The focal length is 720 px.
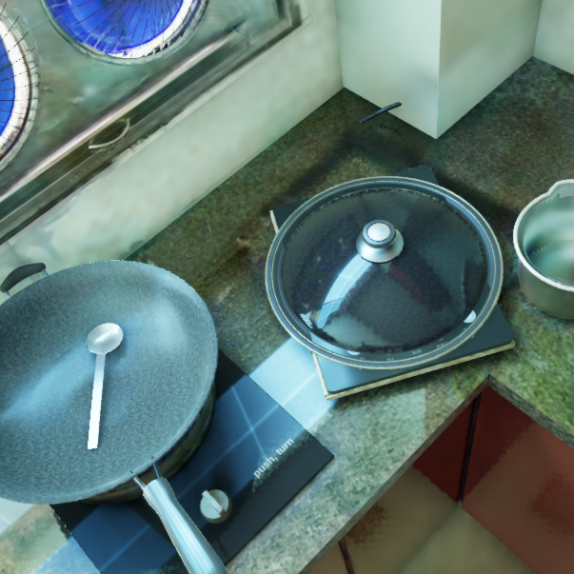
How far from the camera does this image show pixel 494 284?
1.063m

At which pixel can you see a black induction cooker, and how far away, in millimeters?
(335,378), 1017 millimeters

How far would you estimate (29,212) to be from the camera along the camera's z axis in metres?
1.062

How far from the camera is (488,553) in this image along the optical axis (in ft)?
5.299

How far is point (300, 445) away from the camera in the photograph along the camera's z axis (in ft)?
3.270

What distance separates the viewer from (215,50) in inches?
44.70

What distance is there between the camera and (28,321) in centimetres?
104.6

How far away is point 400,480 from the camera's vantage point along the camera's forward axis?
1133 mm

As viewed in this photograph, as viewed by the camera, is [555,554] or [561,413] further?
[555,554]

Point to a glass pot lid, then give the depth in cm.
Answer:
(404, 298), 103.0 cm

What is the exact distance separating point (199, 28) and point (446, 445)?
0.796 meters

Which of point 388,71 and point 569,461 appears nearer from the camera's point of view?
point 569,461

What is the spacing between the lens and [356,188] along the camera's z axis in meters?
1.207

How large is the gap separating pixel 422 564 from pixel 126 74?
1.219 meters

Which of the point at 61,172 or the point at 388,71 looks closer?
the point at 61,172

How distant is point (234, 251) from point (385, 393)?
36.4 cm

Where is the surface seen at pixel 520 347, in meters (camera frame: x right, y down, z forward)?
(0.337, 0.088, 1.041)

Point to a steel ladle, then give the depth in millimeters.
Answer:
[101,339], 1056 millimeters

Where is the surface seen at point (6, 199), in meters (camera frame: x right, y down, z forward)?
(-0.397, -0.124, 1.017)

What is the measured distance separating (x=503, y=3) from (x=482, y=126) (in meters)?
0.208
